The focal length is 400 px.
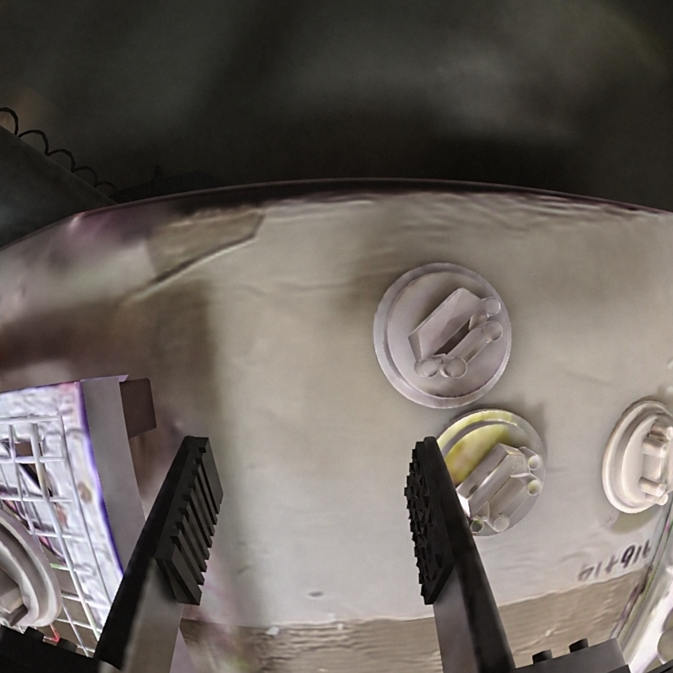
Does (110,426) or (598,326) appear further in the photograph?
(598,326)

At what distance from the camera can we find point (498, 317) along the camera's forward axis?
0.169 m

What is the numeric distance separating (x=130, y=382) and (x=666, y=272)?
30.3 cm

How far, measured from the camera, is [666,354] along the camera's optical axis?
181 millimetres

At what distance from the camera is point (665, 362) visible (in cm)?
18.1

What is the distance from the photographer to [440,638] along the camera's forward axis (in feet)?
0.225

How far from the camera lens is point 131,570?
0.204 ft

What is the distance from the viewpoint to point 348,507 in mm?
177

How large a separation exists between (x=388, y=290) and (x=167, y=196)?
129 mm

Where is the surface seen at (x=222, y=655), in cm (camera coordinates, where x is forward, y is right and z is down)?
(17.4, -6.8, 19.0)

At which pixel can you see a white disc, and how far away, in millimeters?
(636, 466), 165 millimeters

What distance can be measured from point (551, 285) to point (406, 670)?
0.236 metres

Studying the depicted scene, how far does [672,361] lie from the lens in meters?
0.181

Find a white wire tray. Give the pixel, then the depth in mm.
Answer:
(96, 538), 115 mm

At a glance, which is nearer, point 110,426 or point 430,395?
point 110,426

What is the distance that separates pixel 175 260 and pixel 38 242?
4.14 inches

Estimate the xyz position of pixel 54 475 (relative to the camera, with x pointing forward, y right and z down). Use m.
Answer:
(0.117, -0.107, 0.051)

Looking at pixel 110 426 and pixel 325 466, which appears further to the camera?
pixel 325 466

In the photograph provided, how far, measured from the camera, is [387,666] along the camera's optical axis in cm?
17.3
